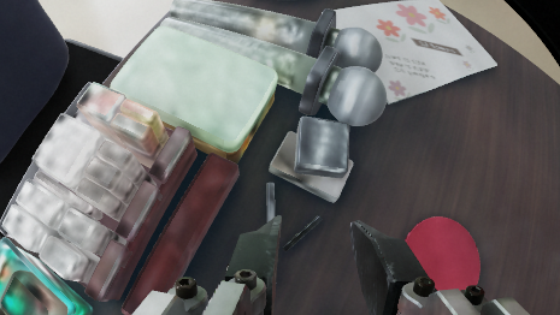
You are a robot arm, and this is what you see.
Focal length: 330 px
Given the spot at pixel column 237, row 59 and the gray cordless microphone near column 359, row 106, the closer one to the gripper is the gray cordless microphone near column 359, row 106.
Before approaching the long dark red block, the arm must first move nine centimetres to the left and four centimetres down.
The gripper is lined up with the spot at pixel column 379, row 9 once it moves ten centimetres to the right and eighteen centimetres up.
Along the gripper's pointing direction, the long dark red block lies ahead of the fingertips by eight centimetres.
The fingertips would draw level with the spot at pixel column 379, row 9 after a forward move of twenty-nine centimetres.
